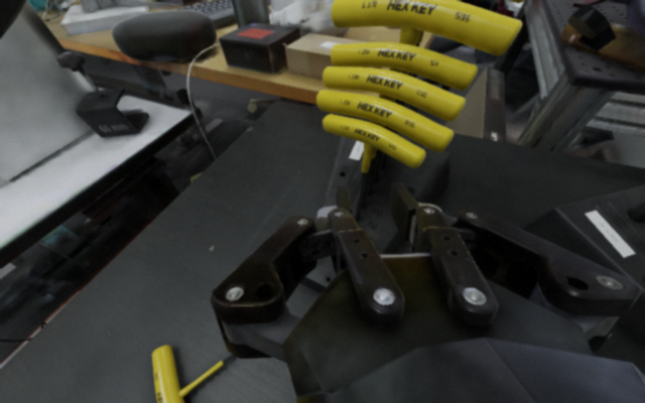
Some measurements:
Forward gap along the tool axis between gripper tips and the yellow hex key at 402,60?
A: 16 mm
B: 26 mm
C: 10 mm
D: 42 mm
D

Looking at the image, how far left or right of the fingertips is the yellow hex key at 402,60?
A: 24 mm to the left
B: 24 mm to the right
B

Compute the x-y correction (end-effector frame, no approach) needed to point the gripper at pixel 326,95.
A: 28 mm to the left, then 60 mm up
B: 28 mm to the right, then 60 mm up
C: 28 mm to the right, then 60 mm down
D: 28 mm to the left, then 60 mm down
A

In the left-right direction, how far is pixel 172,227 from the fingers?
A: 203 mm to the left
B: 203 mm to the right
A

Is pixel 248,224 less than 91 mm from where the fingers end?
A: Yes
B: No
B

What distance separates pixel 326,95 from the camera?
A: 402 mm
B: 188 mm
B

Looking at the wrist camera feed, what's the up/down separation between the yellow hex key at 402,60 and the gripper's pointing line?
A: 83 mm down
B: 83 mm up
B

